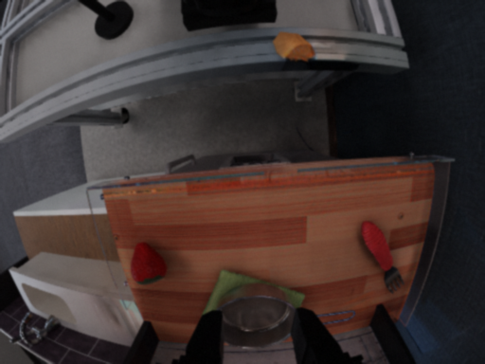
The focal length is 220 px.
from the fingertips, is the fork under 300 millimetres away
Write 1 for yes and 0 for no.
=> 1
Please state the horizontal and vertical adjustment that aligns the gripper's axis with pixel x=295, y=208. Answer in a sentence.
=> Slide 42 millimetres right and 40 millimetres up.
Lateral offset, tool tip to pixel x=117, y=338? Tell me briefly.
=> Should be 223 millimetres left.
